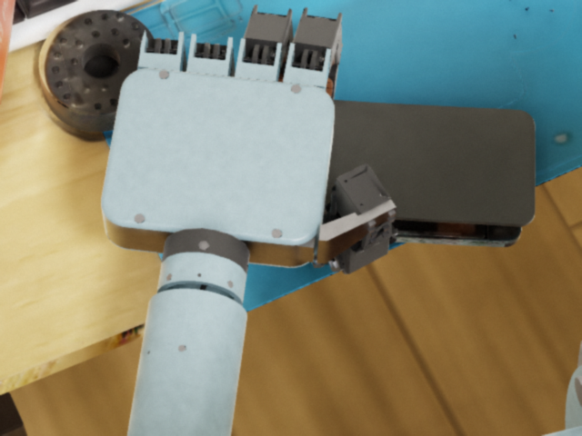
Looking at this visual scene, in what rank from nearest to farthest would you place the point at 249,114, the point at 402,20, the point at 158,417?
the point at 158,417 → the point at 249,114 → the point at 402,20

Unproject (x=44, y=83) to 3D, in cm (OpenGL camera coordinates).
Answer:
(-14.0, 7.6, -117.3)

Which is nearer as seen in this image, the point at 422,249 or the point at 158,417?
the point at 158,417

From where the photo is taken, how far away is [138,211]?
1006 millimetres

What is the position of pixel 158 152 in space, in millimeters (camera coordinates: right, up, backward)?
(-65, 33, -1022)

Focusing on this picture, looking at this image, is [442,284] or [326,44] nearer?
[326,44]

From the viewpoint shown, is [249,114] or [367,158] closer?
[249,114]

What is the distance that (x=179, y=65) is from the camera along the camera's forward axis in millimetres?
1047

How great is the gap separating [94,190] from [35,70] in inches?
3.41

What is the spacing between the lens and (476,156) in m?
1.142

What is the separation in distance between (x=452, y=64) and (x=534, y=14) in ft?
0.198

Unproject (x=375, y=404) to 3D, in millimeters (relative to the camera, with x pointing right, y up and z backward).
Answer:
(78, -173, -1914)

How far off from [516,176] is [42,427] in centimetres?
87.2

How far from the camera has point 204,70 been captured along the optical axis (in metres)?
1.046

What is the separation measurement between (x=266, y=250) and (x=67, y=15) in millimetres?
264

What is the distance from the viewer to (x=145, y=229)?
1.005 metres

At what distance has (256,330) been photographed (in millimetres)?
1946

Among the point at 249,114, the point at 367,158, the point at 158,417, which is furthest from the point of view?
the point at 367,158

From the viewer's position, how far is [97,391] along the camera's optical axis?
191.9cm

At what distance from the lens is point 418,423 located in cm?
190.6

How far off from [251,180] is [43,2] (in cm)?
24.5

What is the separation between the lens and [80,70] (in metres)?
1.174

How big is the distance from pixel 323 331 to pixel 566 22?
771mm
